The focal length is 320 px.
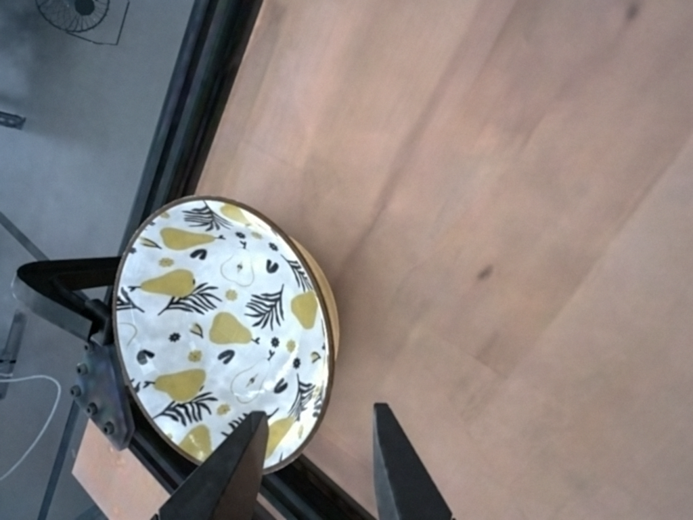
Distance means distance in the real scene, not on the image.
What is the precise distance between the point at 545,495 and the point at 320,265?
149 mm

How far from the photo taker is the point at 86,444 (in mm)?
280

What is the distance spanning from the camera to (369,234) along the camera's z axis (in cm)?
16.2

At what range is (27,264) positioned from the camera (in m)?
0.220

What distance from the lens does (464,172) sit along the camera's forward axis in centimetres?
14.2

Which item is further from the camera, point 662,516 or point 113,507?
point 113,507

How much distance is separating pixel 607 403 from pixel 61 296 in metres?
0.311

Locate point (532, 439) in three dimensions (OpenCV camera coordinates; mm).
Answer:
(83, 80, 140)

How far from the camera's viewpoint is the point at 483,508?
15.1cm

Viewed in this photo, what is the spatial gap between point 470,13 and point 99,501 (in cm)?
44.4

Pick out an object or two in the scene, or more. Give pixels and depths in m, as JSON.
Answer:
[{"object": "patterned bowl", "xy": [252, 300], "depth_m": 0.181}]

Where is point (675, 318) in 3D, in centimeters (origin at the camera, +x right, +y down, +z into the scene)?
(12.4, 2.2, 11.9)

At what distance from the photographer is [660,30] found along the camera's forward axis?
11.4 cm

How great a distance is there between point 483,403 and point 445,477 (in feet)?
0.145

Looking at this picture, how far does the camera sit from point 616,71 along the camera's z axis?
120 millimetres

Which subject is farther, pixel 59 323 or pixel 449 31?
pixel 59 323

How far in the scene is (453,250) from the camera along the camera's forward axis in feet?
0.482

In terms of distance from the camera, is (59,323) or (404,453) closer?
(404,453)
